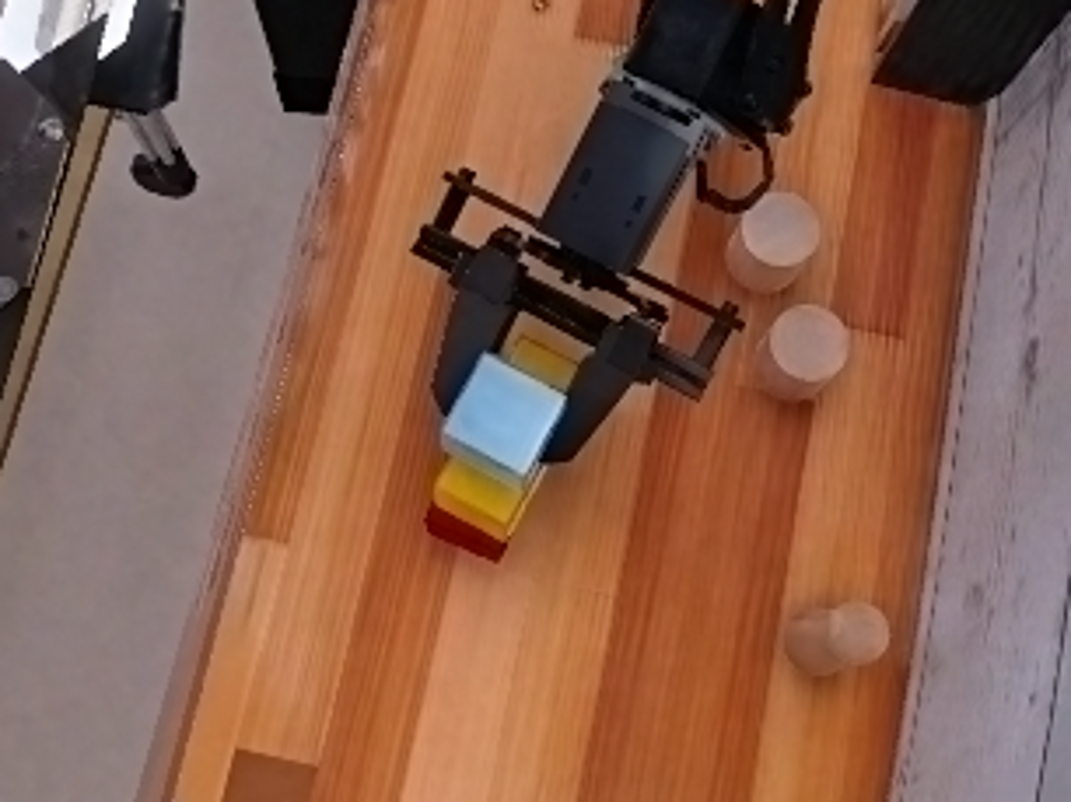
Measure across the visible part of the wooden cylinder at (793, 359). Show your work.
Real size ~ 3.9 cm
Endpoints: (763, 390), (836, 317)
Size in the image = sqrt((836 - 763)**2 + (390 - 317)**2) = 103 px
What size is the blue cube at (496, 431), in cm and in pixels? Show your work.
Real size ~ 3.4 cm
Endpoints: (478, 468), (527, 371)
Size in the image = sqrt((527 - 478)**2 + (468 - 371)**2) = 109 px
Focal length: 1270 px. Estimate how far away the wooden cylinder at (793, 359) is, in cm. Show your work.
Depth = focal length * real size / size in the image = 1270 * 3.9 / 103 = 48.1 cm
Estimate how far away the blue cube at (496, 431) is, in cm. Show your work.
Depth = focal length * real size / size in the image = 1270 * 3.4 / 109 = 39.6 cm
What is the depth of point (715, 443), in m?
0.476
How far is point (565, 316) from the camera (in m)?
0.387
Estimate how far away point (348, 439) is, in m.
0.475
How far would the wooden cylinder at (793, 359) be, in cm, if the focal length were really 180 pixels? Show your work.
Depth = focal length * real size / size in the image = 180 * 3.9 / 103 = 6.8 cm
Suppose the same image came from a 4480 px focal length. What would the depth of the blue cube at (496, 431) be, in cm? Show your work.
Depth = focal length * real size / size in the image = 4480 * 3.4 / 109 = 139.7 cm
